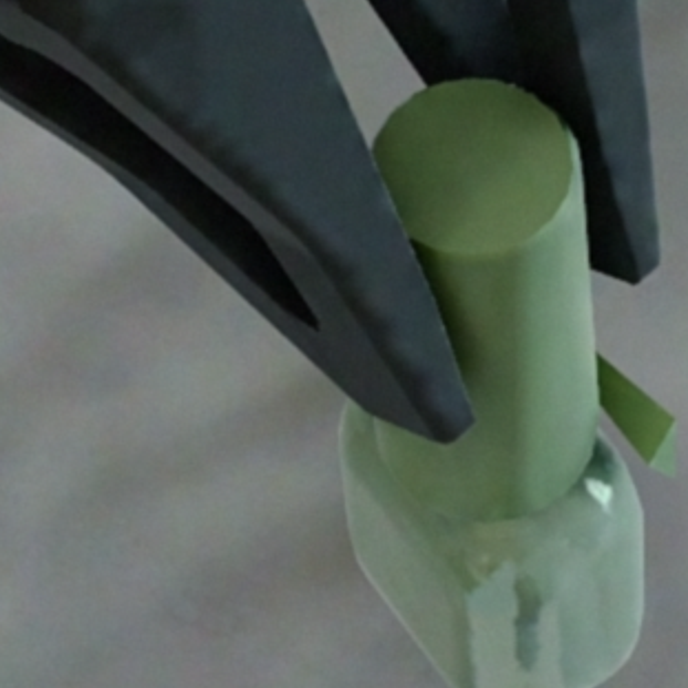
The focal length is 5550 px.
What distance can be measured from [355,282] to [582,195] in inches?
0.97

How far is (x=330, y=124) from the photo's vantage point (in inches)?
17.60

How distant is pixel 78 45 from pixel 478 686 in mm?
121

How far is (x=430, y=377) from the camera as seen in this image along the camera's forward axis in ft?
1.549

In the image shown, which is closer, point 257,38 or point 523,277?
point 257,38

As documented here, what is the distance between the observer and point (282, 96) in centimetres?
44.1

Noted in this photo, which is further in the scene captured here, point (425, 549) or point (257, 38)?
point (425, 549)

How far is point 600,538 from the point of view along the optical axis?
50.9cm

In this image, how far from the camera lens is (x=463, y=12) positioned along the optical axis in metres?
0.487

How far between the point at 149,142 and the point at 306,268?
0.023 meters

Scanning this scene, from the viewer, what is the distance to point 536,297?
0.473 metres

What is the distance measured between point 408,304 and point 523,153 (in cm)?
1.7

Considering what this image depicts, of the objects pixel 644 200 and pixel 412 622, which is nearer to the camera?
pixel 644 200

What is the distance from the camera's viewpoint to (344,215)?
1.489 feet

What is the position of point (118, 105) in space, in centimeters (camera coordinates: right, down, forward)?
(-1.8, -1.9, 44.0)

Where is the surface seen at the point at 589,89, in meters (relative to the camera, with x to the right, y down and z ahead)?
(0.021, -0.021, 0.468)

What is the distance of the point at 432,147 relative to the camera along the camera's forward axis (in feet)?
1.543

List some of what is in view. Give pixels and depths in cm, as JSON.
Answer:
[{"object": "small green bottle", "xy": [485, 607], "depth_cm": 51.1}]
